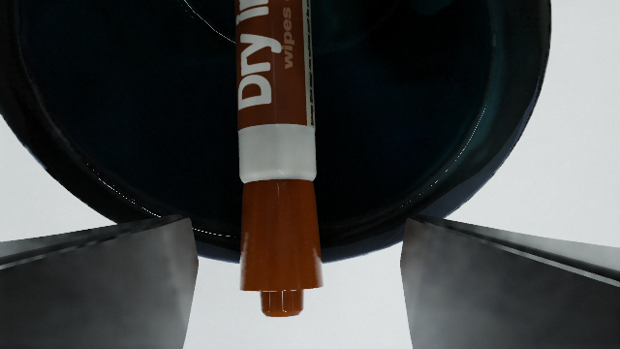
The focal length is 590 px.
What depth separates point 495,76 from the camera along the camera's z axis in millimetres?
105

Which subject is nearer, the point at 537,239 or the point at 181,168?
the point at 537,239

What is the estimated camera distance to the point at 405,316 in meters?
0.305

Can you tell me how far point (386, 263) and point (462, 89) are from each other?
167 mm

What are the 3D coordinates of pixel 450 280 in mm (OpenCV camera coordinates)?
(16, 12, 66)

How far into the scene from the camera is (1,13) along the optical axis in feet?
0.332

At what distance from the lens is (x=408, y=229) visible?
0.091 metres

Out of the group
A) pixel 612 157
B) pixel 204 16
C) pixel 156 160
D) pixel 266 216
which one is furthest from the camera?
pixel 612 157

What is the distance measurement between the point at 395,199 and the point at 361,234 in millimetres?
11

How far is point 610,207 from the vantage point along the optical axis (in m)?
0.249

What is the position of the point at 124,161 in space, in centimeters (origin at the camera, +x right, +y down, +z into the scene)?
(-4.2, -0.3, 13.3)

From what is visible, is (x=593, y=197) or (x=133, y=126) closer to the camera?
(x=133, y=126)

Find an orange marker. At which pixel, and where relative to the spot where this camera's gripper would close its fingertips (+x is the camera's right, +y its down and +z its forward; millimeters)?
(263, 71), offset (-8, -32, 28)

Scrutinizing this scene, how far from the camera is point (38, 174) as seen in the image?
0.251 metres

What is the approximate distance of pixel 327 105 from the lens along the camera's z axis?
172 millimetres

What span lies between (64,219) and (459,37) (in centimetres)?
20.7

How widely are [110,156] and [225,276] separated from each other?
0.169 meters

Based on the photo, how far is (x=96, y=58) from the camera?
0.135 metres
